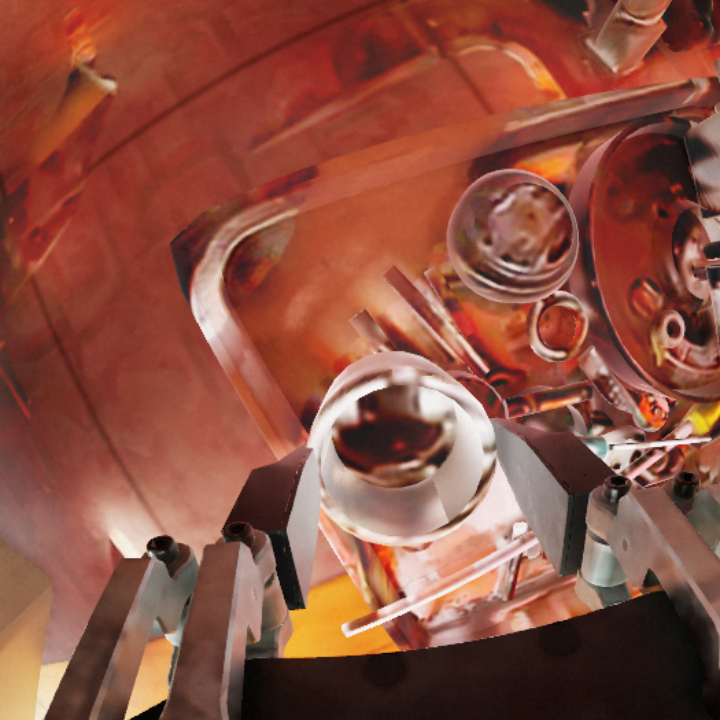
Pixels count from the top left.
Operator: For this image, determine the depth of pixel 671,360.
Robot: ~20.3 cm
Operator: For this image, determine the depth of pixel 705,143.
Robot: ~17.1 cm
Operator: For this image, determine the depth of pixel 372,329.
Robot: ~20.9 cm
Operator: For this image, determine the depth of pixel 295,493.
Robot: ~8.8 cm
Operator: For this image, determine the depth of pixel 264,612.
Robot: ~6.6 cm
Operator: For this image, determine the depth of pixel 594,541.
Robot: ~6.6 cm
